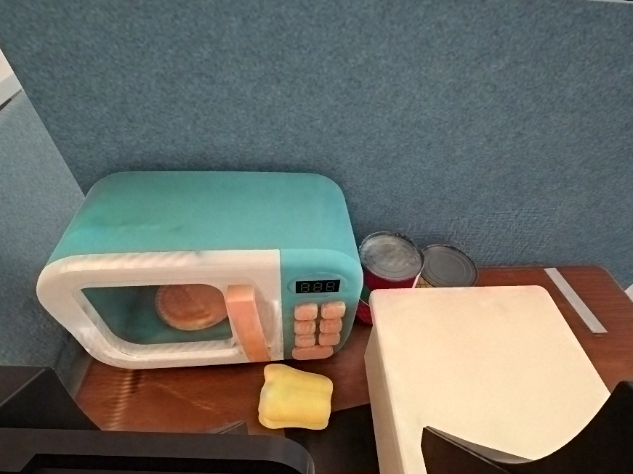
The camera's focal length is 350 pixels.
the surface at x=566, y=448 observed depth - 0.058 metres
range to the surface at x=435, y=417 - 0.206 metres
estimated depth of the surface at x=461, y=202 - 0.350 metres
